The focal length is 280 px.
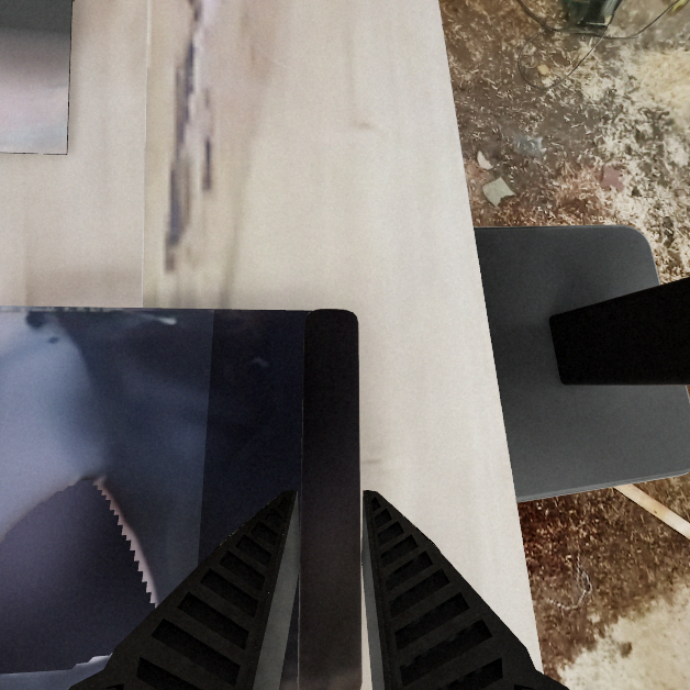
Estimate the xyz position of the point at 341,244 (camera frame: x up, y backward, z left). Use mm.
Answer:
(43, -116, 2)

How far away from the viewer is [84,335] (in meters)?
0.094

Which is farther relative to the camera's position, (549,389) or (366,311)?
(549,389)

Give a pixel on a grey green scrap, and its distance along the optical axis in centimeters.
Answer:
[498,193], 100.9 centimeters

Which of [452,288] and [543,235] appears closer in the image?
[452,288]

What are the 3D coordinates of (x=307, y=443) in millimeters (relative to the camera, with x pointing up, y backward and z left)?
(-32, -91, 13)

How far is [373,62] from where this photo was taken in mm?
132

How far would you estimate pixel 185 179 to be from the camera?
0.365ft

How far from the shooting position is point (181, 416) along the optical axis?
0.303 ft

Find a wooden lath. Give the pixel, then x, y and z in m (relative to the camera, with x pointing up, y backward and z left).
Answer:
[676,519], at (-0.555, -0.891, -1.056)

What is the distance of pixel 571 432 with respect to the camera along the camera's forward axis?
56.5 cm

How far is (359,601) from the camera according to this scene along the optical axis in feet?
0.284

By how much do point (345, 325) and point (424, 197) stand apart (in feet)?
0.248

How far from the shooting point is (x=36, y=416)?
0.292 ft

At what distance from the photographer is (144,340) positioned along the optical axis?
9.5 centimetres

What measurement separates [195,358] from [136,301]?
4.6cm

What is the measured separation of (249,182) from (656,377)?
604 millimetres

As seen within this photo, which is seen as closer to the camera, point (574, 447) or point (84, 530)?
point (84, 530)

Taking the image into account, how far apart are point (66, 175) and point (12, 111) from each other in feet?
0.111
